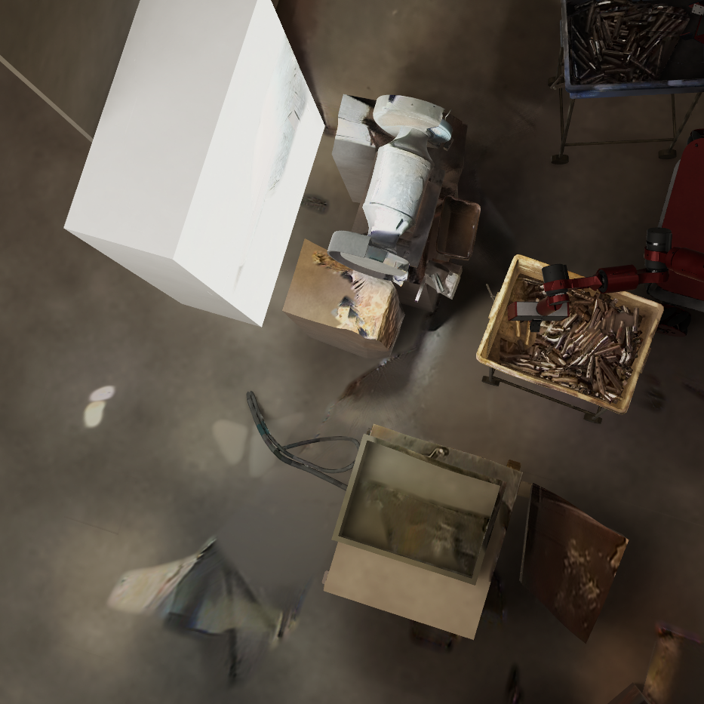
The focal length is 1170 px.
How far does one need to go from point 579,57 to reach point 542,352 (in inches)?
35.67

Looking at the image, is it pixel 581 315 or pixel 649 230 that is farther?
pixel 581 315

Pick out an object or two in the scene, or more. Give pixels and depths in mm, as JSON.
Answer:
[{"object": "metal stand", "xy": [554, 159], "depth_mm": 4245}, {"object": "grey grinder", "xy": [398, 175], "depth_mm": 3326}]

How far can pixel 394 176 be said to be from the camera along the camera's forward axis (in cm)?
332.6

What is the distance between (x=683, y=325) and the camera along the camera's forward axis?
13.189 feet

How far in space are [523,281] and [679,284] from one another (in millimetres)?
614

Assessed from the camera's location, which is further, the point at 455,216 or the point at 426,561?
the point at 455,216

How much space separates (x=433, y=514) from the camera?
3549 millimetres

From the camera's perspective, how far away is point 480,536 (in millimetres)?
3524

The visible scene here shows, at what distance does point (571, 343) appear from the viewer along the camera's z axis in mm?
3489

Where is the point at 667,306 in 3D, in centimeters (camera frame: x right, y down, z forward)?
(108.6, -15.6, 402.4)

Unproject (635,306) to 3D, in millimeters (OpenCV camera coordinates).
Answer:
(846, -135, 3486)

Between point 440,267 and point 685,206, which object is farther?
point 685,206

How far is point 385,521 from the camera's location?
3.56 meters

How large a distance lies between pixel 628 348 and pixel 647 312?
0.579ft

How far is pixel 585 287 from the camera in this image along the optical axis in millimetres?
3214

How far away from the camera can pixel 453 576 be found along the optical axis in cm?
343.1

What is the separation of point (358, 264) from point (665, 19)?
120.5 centimetres
